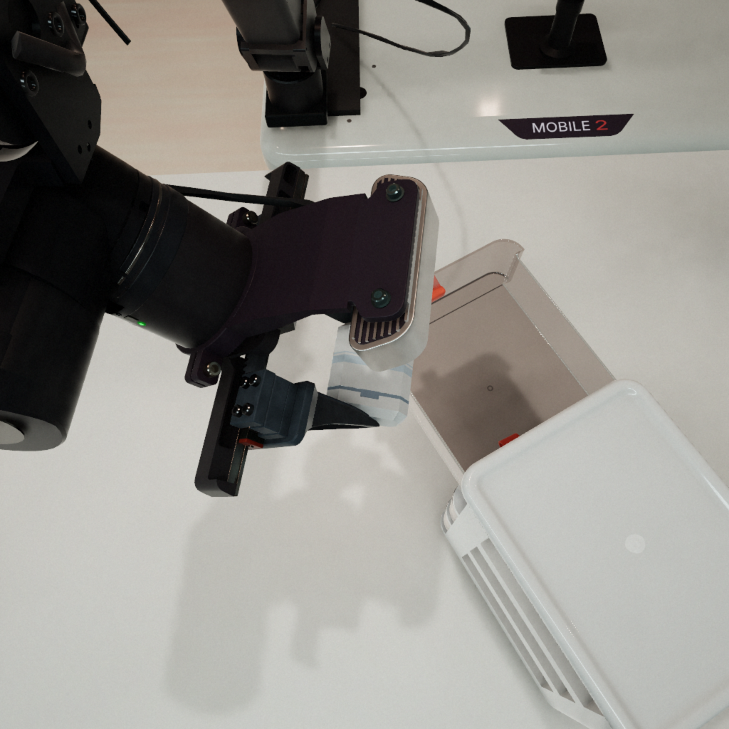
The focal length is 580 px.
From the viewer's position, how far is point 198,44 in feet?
5.904

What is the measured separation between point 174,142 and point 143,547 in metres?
1.445

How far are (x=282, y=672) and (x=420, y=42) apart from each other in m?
0.686

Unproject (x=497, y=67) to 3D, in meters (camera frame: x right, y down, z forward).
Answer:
(0.155, -0.346, 0.680)

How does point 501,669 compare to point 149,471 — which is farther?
point 149,471

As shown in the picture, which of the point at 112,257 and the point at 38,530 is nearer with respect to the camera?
the point at 112,257

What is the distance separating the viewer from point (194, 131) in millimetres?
1658

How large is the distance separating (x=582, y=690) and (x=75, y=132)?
365 millimetres

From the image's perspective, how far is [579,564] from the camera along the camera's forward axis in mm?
319

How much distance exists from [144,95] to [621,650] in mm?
1878

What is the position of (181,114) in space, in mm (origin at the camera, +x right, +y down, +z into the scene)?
(-529, -725, 1686)

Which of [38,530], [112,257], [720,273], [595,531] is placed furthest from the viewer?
[720,273]

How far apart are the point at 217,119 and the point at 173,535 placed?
1.481 m

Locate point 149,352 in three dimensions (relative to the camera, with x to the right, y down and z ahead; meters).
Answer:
(-0.204, -0.012, 0.552)

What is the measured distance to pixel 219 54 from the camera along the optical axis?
5.834ft

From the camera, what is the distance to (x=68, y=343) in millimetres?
183

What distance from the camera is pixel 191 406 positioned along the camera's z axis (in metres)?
0.529

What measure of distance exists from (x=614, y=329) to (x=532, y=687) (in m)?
0.313

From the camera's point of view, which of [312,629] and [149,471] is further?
[149,471]

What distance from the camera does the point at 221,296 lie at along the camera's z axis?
235 mm

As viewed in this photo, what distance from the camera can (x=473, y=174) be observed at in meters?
0.621

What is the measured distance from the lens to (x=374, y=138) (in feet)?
2.121

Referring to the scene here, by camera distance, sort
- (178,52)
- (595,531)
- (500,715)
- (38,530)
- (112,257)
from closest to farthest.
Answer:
(112,257), (595,531), (500,715), (38,530), (178,52)
